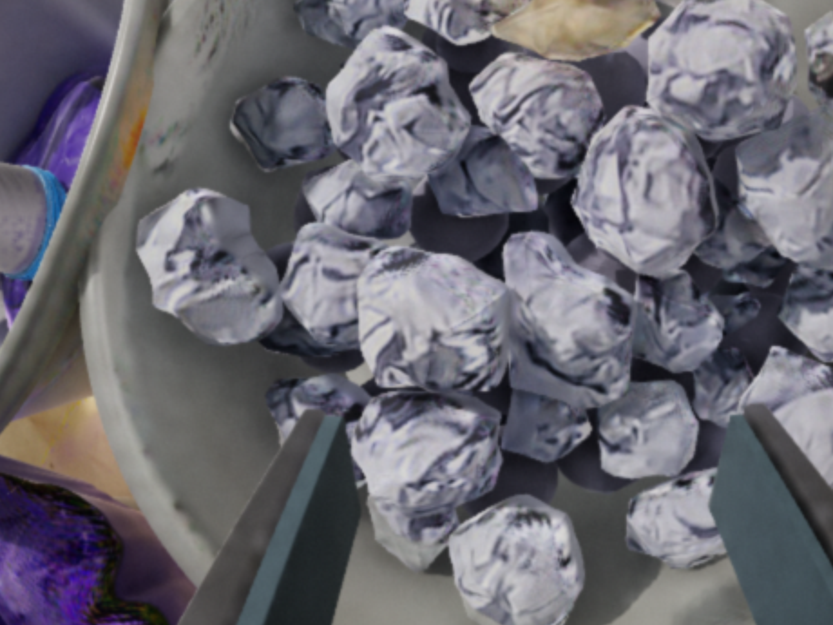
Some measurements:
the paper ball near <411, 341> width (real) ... 4 centimeters
